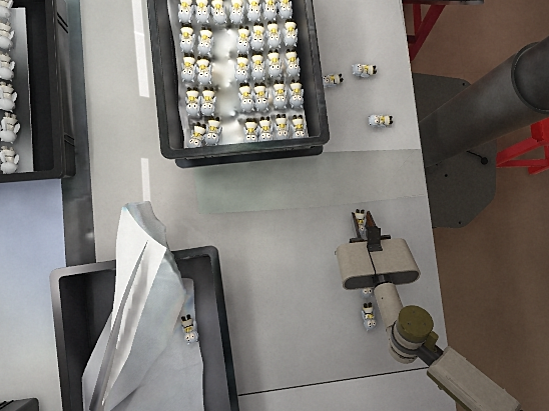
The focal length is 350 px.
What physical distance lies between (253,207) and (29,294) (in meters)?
0.508

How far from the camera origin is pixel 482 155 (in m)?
1.255

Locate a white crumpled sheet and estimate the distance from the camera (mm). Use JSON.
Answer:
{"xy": [140, 233], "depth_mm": 550}

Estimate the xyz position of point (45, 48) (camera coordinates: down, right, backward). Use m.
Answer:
(-0.354, -0.512, -0.823)

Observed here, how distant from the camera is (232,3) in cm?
74.3

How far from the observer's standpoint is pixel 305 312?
79.6cm

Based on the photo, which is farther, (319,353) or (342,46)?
(342,46)

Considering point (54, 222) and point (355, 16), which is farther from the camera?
point (355, 16)

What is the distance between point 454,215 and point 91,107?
46.49 inches

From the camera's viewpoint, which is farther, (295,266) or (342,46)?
(342,46)

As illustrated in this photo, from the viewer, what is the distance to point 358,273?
644mm

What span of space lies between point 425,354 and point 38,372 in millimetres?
774

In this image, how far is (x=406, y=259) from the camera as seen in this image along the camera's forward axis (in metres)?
0.659

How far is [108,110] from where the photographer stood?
81.9cm

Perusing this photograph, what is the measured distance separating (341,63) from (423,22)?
2.797ft

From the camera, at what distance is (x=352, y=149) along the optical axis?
2.735 ft

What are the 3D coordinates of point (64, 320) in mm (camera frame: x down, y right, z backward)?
(220, -398, -692)

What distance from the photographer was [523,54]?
0.673 meters
